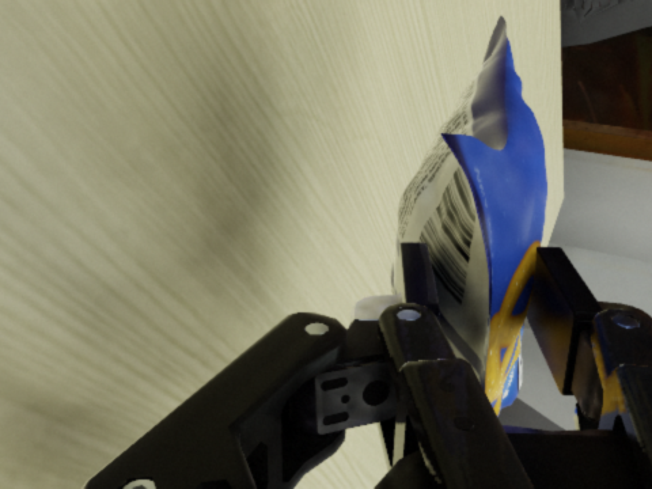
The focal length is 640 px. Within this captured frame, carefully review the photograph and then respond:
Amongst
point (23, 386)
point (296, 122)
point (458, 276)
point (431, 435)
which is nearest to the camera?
point (431, 435)

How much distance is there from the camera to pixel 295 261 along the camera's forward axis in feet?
0.99

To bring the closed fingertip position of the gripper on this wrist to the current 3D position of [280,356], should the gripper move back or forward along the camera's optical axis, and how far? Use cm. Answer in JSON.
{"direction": "back", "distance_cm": 5.9}

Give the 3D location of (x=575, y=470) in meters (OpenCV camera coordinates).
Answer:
(0.036, 0.033, 0.091)

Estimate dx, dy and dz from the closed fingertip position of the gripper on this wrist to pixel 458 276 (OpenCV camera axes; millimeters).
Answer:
(-8, -2, -16)

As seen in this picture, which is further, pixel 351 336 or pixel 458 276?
pixel 458 276

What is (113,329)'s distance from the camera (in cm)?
21.1

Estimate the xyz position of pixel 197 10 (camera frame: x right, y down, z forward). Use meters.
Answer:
(-0.042, -0.077, 0.212)

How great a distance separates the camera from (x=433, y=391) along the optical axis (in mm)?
97

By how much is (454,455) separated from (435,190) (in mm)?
104

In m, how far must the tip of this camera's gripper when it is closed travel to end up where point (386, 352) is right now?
0.06

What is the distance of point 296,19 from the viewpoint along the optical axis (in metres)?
0.26

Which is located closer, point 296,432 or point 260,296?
point 296,432

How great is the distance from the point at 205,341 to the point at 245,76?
10.4 cm

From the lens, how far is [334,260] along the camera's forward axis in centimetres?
33.5

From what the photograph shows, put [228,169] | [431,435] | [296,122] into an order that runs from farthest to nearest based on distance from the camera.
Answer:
[296,122] > [228,169] > [431,435]

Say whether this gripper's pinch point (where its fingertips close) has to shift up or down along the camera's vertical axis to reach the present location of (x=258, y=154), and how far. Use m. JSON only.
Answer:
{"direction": "up", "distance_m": 0.046}

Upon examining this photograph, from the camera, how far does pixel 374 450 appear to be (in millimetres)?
448

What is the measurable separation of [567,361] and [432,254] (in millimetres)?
46

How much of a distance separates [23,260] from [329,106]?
16.2cm

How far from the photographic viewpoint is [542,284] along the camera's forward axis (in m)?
0.16

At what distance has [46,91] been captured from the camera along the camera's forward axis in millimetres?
172

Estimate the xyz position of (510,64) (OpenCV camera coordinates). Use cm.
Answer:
(5.6, -5.4, 19.1)

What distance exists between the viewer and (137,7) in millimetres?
191

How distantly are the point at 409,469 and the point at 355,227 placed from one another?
0.842ft

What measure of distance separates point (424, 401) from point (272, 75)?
0.19 metres

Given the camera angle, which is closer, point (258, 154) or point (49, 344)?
point (49, 344)
